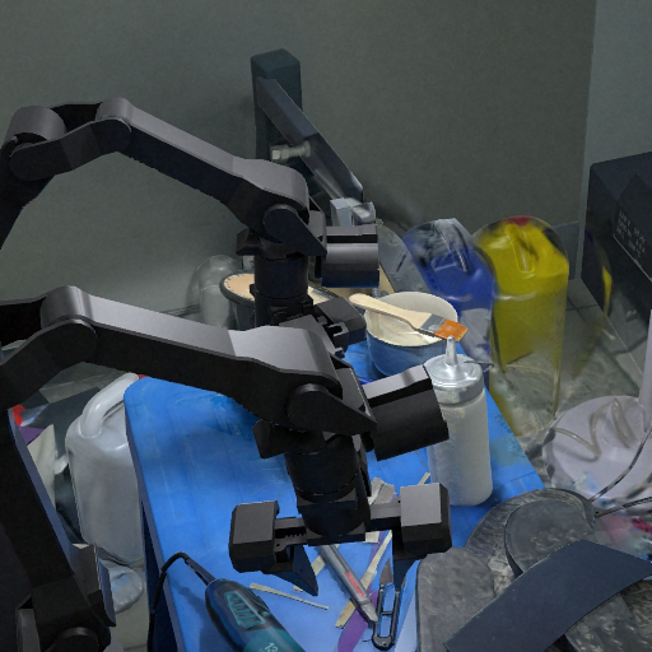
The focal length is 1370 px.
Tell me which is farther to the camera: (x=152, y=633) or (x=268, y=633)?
(x=152, y=633)

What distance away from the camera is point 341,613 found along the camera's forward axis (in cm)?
129.8

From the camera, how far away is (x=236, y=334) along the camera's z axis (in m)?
1.037

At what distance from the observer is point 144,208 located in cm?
227.7

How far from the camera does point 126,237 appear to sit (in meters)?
2.295

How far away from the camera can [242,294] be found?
189.6 cm

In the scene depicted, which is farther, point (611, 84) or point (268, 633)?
point (611, 84)

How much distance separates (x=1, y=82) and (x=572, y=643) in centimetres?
128.5

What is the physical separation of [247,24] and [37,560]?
1.268m

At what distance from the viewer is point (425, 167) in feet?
7.918

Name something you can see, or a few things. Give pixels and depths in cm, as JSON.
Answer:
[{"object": "dark grey shoe sole", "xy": [553, 517], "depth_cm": 136.8}, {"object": "dark rectangular sheet", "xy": [544, 601], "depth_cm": 127.1}, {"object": "black thread snips", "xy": [386, 581], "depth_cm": 133.1}, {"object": "paintbrush", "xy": [433, 322], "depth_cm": 156.7}]

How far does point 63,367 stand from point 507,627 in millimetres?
507

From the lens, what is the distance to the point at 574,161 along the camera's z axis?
8.233 ft

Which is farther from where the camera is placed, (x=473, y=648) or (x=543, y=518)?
(x=543, y=518)

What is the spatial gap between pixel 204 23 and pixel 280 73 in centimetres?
20.6

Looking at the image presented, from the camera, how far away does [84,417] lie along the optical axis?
1923mm

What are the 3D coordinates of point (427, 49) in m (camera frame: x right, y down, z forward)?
(0.168, -0.461, 2.283)

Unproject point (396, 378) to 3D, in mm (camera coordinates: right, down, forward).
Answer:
(56, 42, 1086)
